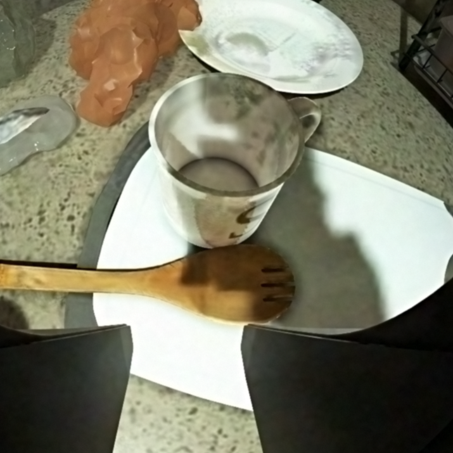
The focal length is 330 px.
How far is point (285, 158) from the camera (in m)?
0.20
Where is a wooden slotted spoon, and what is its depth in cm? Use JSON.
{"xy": [228, 287], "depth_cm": 24.4}
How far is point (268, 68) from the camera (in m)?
0.34
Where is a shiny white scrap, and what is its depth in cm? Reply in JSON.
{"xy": [11, 123], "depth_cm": 29.0}
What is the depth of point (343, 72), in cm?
31.4
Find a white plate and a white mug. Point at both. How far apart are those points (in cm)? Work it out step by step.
White plate: pixel (291, 54), depth ≈ 35.3 cm
White mug: pixel (214, 185), depth ≈ 27.5 cm
Difference in the image plane ≈ 20.8 cm
Depth difference = 35.3 − 27.5 = 7.8 cm
Distance = √(difference in the image plane² + depth difference²) = √(20.8² + 7.8²) = 22.2 cm
